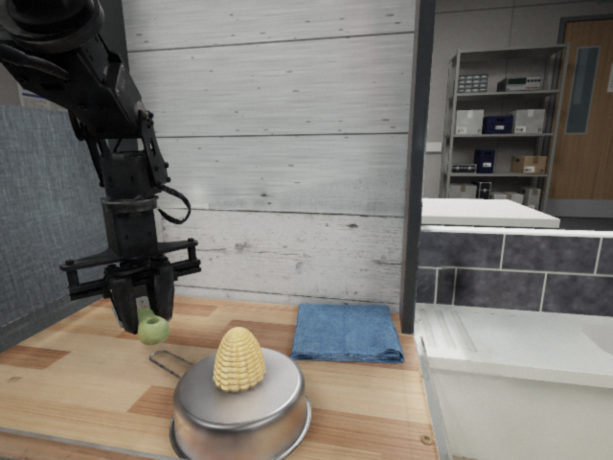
<question>Which is nearest the camera out of the blue cloth at <316, 333> and the yellow corn at <236, 353>?
[A] the blue cloth [B] the yellow corn</question>
<answer>[B] the yellow corn</answer>
<question>Between the yellow corn at <236, 353> and the blue cloth at <316, 333>, what's the distance?
[A] 13.5cm [B] 6.3cm</question>
<answer>[A] 13.5cm</answer>
<question>Does the surface at <175, 313> lie beyond 27cm of the camera?
[A] Yes [B] No</question>
<answer>[A] Yes</answer>
<question>Guess how far the surface at <41, 50> is from the lens.
[A] 28.6cm [B] 46.1cm [C] 17.7cm</question>
<answer>[C] 17.7cm</answer>
<question>Guess how far the surface at <171, 190> is from the lens.
[A] 28.7cm [B] 55.6cm [C] 107.6cm [D] 208.2cm</question>
<answer>[A] 28.7cm</answer>
<question>Give me the direct distance from the surface at <41, 50> to the surface at <45, 57>.
[A] 9.0cm [B] 1.4cm [C] 2.6cm [D] 4.9cm</question>
<answer>[B] 1.4cm</answer>
<question>Is the surface at <45, 57> less than 10cm out from the lens?
[A] Yes [B] No</question>
<answer>[B] No</answer>
